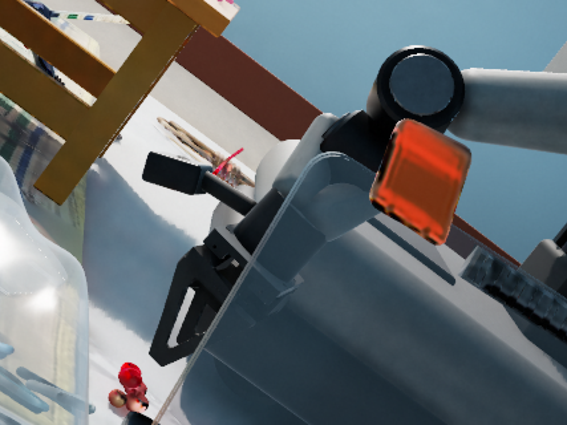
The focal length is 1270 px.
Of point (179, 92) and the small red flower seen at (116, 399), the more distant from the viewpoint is point (179, 92).
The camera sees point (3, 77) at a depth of 1.3m.
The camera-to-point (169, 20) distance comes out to 1.3m.
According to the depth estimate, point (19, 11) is 1.6m from the camera.
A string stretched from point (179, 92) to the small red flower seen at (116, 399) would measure 1.8m.
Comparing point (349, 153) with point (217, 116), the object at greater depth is point (217, 116).
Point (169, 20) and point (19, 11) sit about 0.4m from each other.
